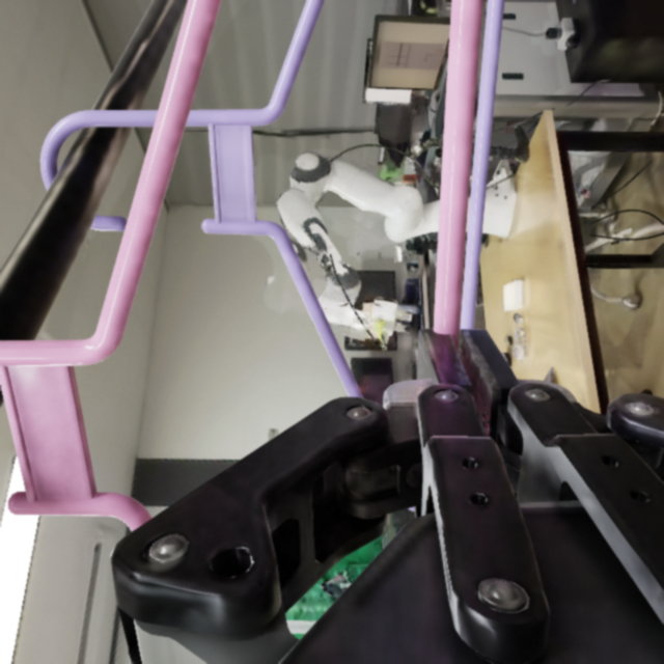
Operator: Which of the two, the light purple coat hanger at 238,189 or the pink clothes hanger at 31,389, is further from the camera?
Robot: light purple coat hanger
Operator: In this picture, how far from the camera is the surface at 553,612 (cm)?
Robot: 8.0
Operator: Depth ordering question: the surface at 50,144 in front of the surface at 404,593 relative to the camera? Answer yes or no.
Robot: No
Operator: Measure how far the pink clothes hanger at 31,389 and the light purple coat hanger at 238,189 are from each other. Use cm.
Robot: 14.8
